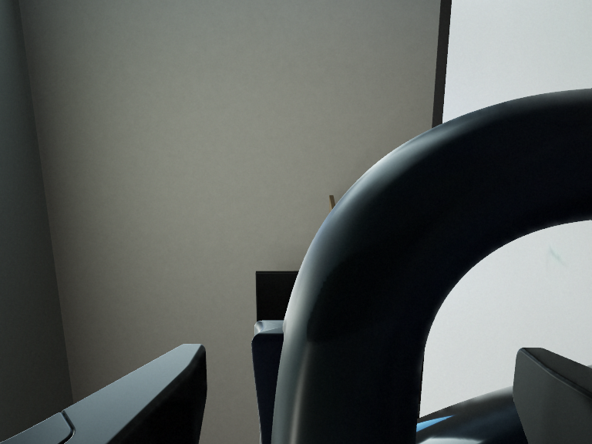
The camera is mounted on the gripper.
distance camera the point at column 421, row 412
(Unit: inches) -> Looks like 38.5 inches.
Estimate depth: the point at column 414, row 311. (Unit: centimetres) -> It's about 11.3 centimetres away.
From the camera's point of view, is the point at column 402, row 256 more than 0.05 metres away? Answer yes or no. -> Yes
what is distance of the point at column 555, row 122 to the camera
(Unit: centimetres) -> Estimated at 10.9 centimetres.
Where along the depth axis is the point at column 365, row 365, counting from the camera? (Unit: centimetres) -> The point at column 365, row 365 sits about 11.3 centimetres away.
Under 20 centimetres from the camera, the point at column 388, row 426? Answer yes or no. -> Yes
